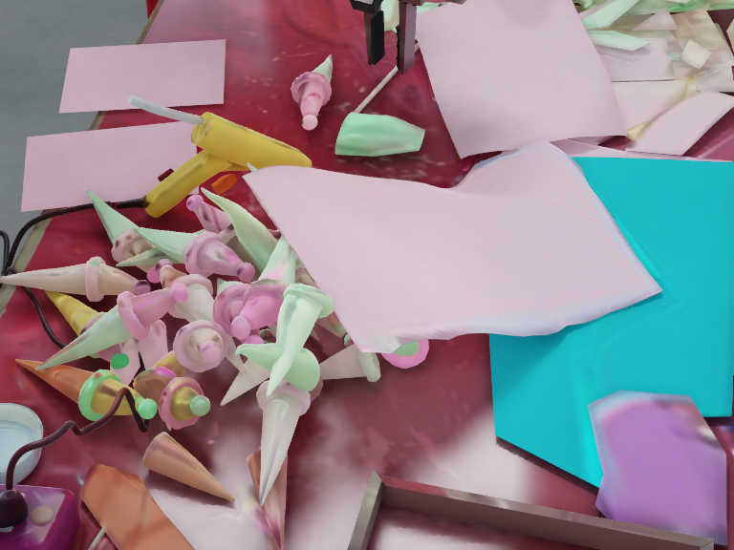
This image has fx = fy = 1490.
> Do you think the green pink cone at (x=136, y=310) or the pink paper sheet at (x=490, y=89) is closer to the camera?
the green pink cone
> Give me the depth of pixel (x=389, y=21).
144.2 cm
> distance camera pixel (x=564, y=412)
105.2 cm
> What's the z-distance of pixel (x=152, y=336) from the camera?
109.3 cm
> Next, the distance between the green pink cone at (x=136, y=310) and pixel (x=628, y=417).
35.5 cm
